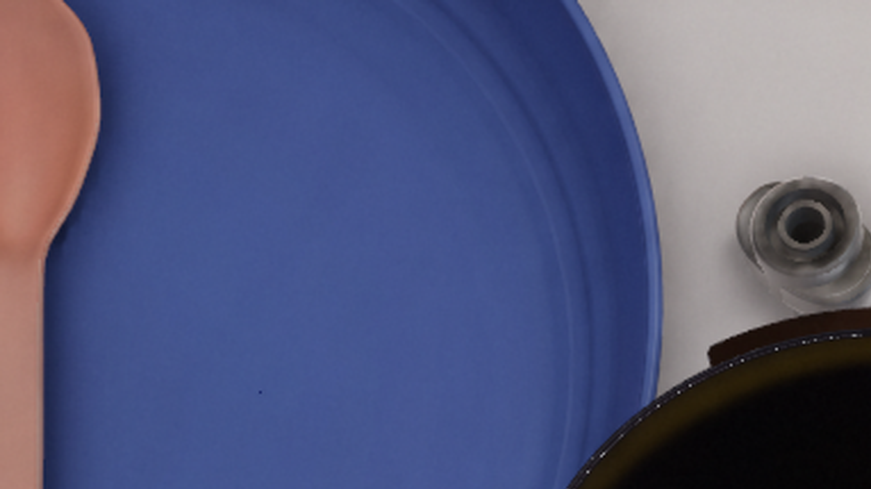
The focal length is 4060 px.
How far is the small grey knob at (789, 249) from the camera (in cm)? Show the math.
Actual span ≈ 2.4 cm
Opposite edges: (744, 259), (870, 234)
Span in the image = √((870 − 744)² + (259 − 234)²) = 128 px
Depth = focal length × actual span / span in the image = 4060 × 2.4 / 128 = 76.1 cm
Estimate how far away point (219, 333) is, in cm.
76.0
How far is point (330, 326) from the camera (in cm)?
75.9
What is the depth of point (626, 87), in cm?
77.6
